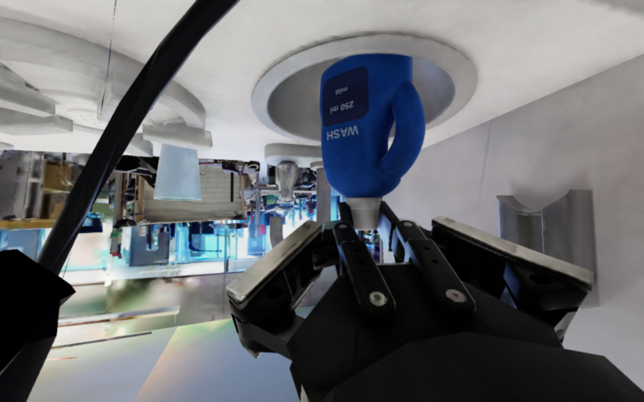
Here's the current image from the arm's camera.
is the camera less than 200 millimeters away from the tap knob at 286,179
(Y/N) N
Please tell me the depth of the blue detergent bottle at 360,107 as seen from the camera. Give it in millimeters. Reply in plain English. Along the camera's viewing axis, the blue detergent bottle at 360,107 is 148 millimeters out.
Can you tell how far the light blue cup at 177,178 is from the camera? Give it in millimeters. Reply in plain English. From where the picture was taken, the light blue cup at 177,178 is about 248 millimeters away.
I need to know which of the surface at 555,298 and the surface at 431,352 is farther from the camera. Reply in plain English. When the surface at 555,298 and the surface at 431,352 are compared by camera distance, the farther is the surface at 555,298.
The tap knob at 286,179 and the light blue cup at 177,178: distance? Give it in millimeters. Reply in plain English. In the real scene, the tap knob at 286,179 and the light blue cup at 177,178 are separated by 121 millimeters, point to point.
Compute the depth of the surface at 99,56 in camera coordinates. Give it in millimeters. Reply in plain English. The estimated depth of the surface at 99,56 from the camera is 108 millimeters.
